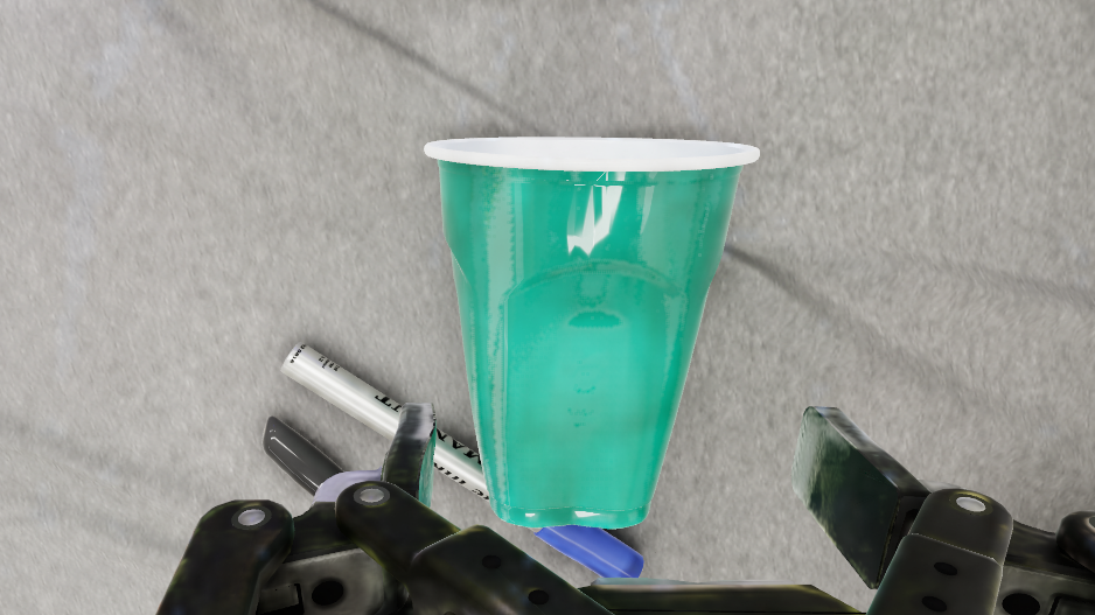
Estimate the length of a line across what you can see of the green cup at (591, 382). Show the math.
Physical span ≈ 13.8 cm
Edges: (591, 137), (591, 526)
Span in the image = 526 − 137 = 389 px
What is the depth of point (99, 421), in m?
0.28
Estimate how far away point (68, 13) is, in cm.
24.5
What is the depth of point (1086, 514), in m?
0.11
